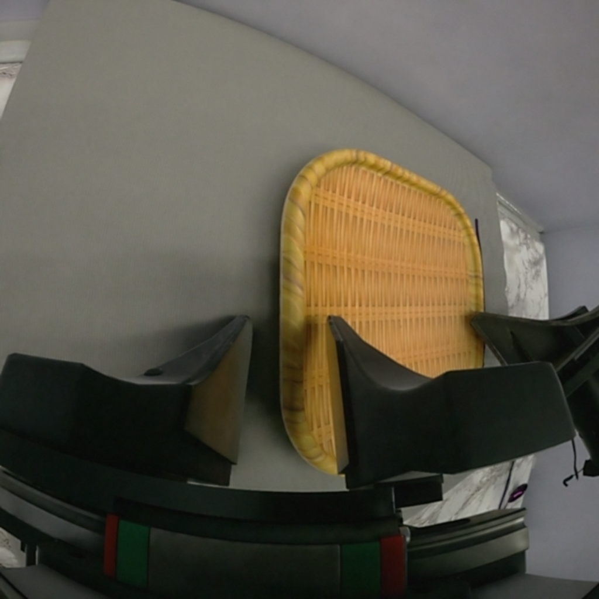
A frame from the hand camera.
Q: Would the gripper have to move left or right to meet the spot at pixel (x=129, y=231)?
A: left
Q: Gripper aimed at the spot at pixel (x=96, y=209), within 5 centimetres?
A: no
Q: Tell me the sideways offset of the spot at pixel (x=103, y=18) relative to the end effector. Report lengths in centimeters. A rough figure will do. Don't use digits.
A: ten centimetres to the left
Q: How far from the camera would you say the spot at pixel (x=103, y=18) is, in centimeters? A rough figure will do. Don't use digits.
A: nine centimetres
Q: what's the forward distance to the spot at pixel (x=129, y=231) from the fingertips along the approach axis
Report lengths in centimeters. A rough figure will do. Don't use digits.
A: two centimetres
